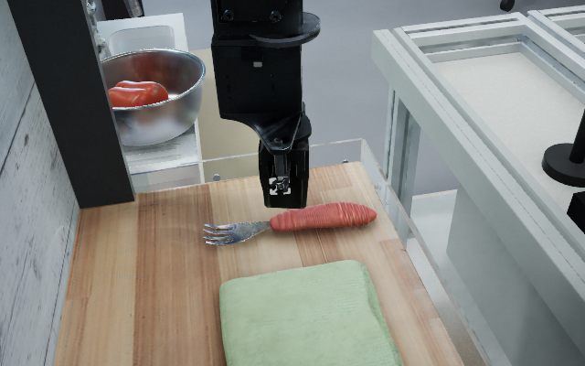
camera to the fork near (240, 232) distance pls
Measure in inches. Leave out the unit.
17.1
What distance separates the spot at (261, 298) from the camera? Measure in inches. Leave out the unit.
14.7
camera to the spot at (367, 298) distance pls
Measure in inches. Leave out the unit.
14.7
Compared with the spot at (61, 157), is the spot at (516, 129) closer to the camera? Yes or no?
no
